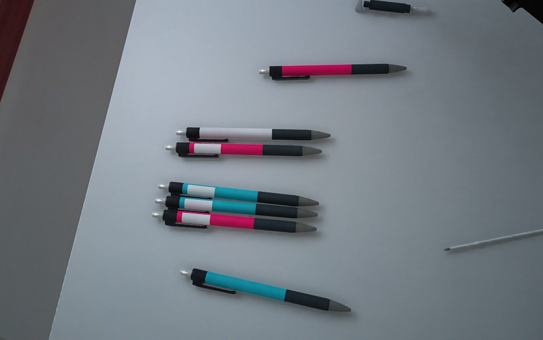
The range from the camera to point (345, 68) is 59.1 centimetres.
Seen from the camera, the white pen at pixel (239, 132) lies at a depth of 56.2 centimetres.
The z-distance from the camera to point (243, 198) is 53.5 centimetres.
